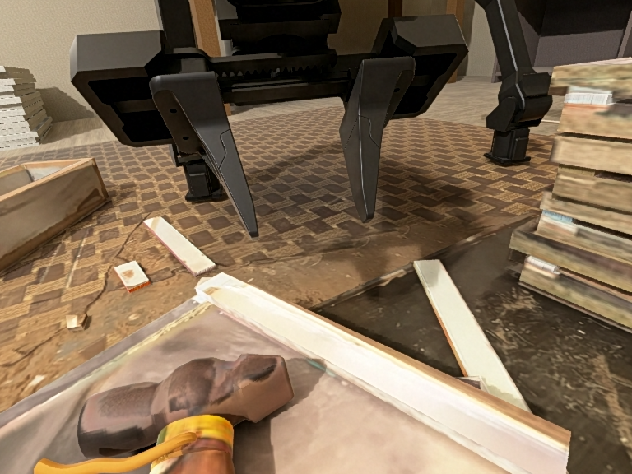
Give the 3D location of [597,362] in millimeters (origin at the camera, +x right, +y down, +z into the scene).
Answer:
(203, 90, 245)

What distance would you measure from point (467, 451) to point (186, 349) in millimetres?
145

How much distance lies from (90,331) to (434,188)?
543mm

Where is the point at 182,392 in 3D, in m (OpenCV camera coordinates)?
(-0.050, 0.059, 0.129)

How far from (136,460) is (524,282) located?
0.346 m

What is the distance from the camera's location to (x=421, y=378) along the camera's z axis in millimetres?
156

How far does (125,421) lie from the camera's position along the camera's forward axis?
128 mm

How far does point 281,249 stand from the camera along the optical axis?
45.0 cm

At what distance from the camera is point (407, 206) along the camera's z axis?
0.547m

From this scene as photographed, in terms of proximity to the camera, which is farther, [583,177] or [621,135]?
[583,177]

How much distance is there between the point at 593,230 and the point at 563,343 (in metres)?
0.095

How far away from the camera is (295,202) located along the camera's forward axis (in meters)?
0.594

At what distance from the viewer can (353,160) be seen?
18.1cm

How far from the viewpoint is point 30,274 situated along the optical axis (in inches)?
17.20

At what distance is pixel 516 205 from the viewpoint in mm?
523

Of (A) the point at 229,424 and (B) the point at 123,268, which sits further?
(B) the point at 123,268

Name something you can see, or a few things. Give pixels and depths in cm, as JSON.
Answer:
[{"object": "white wooden strip", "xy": [451, 307], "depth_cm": 29.8}]

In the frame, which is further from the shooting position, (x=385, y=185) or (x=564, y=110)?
(x=385, y=185)
